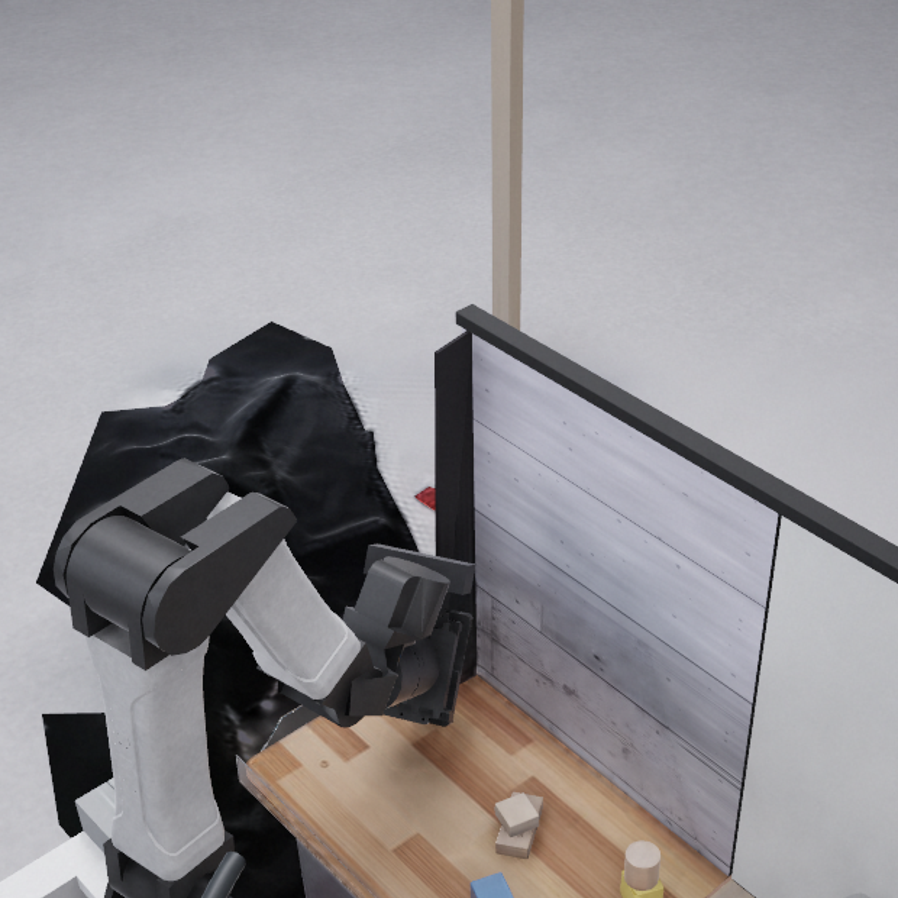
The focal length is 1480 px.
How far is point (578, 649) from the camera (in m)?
1.27
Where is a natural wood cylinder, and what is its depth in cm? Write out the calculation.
Position in the image: (643, 871)
Endpoints: (642, 840), (642, 890)
Size in the image = 890 - 840 = 50 px
True size ≈ 4.0 cm
Distance from the camera = focal length * true size / size in the image = 1480 * 4.0 / 50 = 118.4 cm
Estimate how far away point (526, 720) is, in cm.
138.9
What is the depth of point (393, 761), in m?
1.35
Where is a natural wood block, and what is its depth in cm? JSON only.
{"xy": [526, 819], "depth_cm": 126.1}
